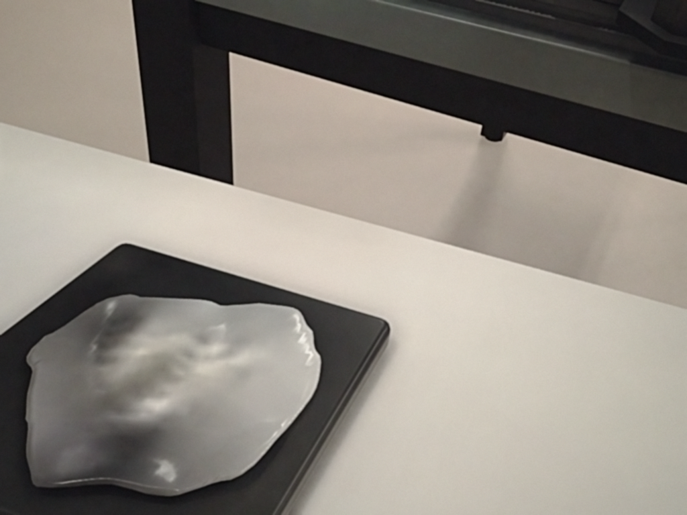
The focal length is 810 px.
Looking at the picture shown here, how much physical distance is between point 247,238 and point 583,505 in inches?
5.71

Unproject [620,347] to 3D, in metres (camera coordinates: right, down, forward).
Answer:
(0.089, 0.029, 0.259)

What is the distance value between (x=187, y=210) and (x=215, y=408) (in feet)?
0.357

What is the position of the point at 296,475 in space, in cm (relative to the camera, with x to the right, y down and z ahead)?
(-1.2, 5.5, 20.3)

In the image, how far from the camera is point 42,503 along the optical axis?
19.2 centimetres

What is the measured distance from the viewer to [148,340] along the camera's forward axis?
23.2cm

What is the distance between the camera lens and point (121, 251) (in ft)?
0.874

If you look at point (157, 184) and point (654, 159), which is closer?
point (157, 184)

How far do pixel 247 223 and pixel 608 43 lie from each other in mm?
215

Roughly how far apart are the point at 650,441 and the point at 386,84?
346mm

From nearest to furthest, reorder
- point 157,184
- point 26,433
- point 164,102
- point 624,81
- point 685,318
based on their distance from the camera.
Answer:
point 26,433 < point 685,318 < point 157,184 < point 624,81 < point 164,102

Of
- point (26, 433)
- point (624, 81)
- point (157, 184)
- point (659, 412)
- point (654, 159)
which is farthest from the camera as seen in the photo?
point (654, 159)

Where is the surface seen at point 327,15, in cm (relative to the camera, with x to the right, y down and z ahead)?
(-0.9, -13.6, 45.2)

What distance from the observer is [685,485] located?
21.9cm

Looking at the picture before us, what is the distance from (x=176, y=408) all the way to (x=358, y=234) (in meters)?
0.109

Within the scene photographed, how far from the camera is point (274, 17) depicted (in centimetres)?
46.8

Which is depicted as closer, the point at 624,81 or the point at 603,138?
the point at 624,81

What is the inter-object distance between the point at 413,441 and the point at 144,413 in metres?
0.074

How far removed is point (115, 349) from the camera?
0.228 metres

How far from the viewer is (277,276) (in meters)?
0.276

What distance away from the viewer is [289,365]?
22.8 cm

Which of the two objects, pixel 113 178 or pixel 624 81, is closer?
pixel 113 178

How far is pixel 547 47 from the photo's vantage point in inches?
15.92
